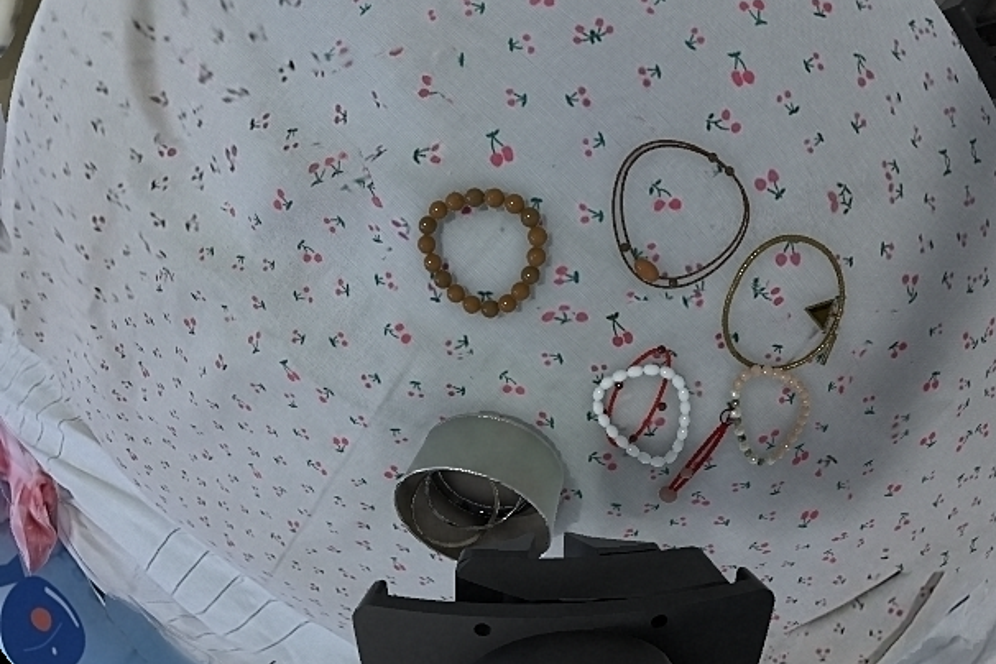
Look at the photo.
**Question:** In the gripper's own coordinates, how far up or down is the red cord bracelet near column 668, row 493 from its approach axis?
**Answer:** 1.0 cm down

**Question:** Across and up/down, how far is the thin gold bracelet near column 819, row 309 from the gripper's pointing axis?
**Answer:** 14.7 cm right and 10.5 cm up

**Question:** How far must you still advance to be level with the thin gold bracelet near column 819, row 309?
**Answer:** 1.4 cm

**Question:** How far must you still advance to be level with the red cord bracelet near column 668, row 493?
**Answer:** 8.3 cm

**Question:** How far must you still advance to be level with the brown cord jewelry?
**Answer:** 3.1 cm

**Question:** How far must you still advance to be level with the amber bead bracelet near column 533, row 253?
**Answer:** 3.5 cm

